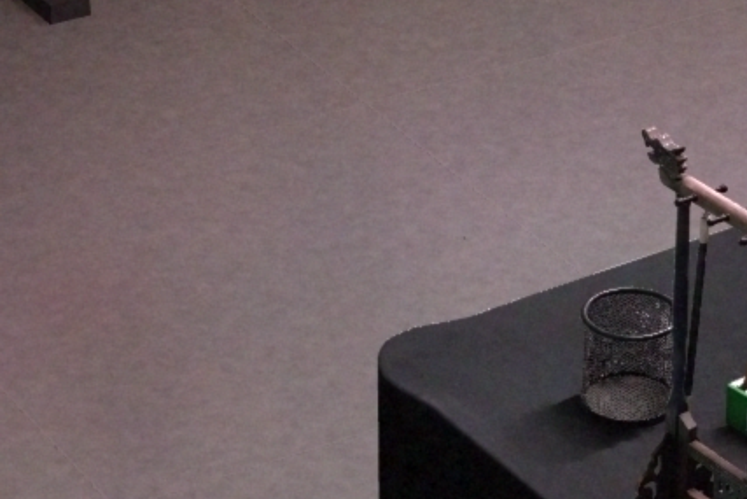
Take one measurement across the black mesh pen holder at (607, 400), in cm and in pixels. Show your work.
True size: about 12.8 cm
Opposite edges: (627, 287), (627, 428)
Size in the image = 428 - 287 = 141 px
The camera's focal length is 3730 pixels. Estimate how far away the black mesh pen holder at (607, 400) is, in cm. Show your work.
Depth = focal length * true size / size in the image = 3730 * 12.8 / 141 = 338.6 cm
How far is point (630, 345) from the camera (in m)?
3.428
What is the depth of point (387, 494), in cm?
344.5
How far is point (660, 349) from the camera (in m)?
3.274
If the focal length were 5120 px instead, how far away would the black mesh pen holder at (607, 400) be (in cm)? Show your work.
Depth = focal length * true size / size in the image = 5120 * 12.8 / 141 = 464.8 cm
